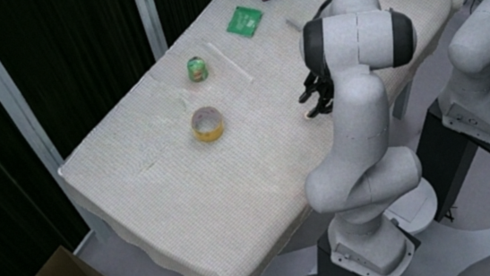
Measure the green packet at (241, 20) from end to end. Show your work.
Real size ≈ 8.1 cm
Endpoints: (232, 18), (257, 24)
Apparent size = √((257 - 232)² + (24 - 18)²) = 26 px
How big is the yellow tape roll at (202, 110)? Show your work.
Real size ≈ 10.0 cm
Endpoints: (201, 107), (213, 141)
Apparent size = √((213 - 201)² + (141 - 107)²) = 36 px
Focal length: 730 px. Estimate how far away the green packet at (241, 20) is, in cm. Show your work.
Distance from the camera = focal length · real size / apparent size = 730 · 8.1 / 26 = 227.4 cm
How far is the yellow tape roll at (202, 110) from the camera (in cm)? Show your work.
Distance from the camera = focal length · real size / apparent size = 730 · 10.0 / 36 = 202.8 cm
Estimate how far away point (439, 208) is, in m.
2.45
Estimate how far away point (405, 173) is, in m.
1.52
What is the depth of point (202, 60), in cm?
207.0
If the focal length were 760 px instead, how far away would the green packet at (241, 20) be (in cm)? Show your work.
Distance from the camera = focal length · real size / apparent size = 760 · 8.1 / 26 = 236.8 cm
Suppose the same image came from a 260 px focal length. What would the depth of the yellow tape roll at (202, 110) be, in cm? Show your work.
Distance from the camera = focal length · real size / apparent size = 260 · 10.0 / 36 = 72.2 cm
